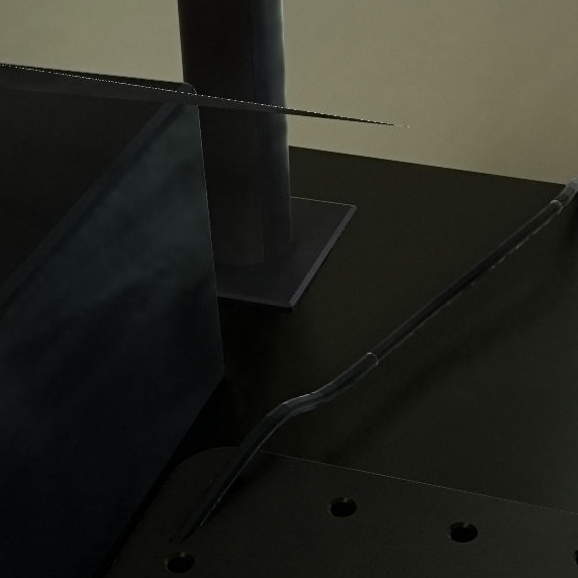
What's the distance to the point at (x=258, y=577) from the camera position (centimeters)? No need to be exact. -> 33
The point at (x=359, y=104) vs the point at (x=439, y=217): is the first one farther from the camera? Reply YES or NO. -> YES
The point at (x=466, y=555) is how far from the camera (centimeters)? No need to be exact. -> 34
